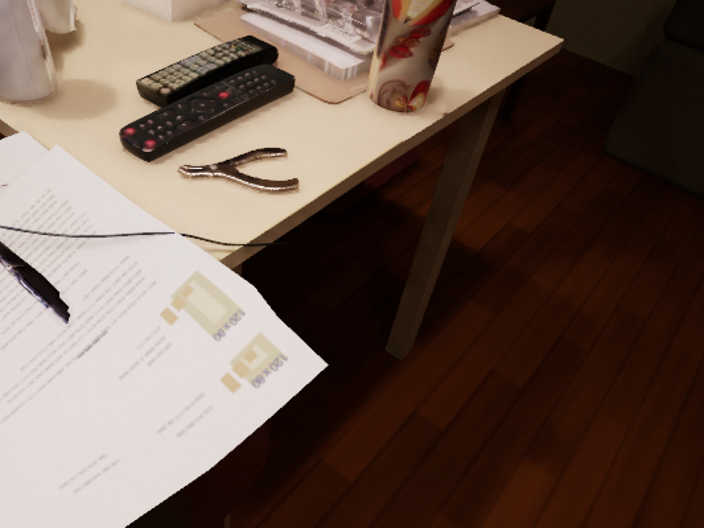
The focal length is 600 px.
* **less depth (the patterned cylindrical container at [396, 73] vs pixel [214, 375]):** Pixel [214, 375]
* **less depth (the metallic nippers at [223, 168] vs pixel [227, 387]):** Pixel [227, 387]
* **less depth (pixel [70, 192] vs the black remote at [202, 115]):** Pixel [70, 192]
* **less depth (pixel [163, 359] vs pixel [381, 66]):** Pixel [163, 359]
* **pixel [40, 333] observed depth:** 0.361 meters
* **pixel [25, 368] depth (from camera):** 0.341 meters
